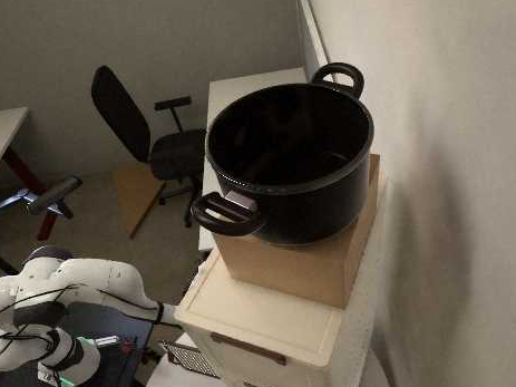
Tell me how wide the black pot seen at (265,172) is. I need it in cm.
24.4
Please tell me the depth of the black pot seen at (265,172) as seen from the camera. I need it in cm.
71.3
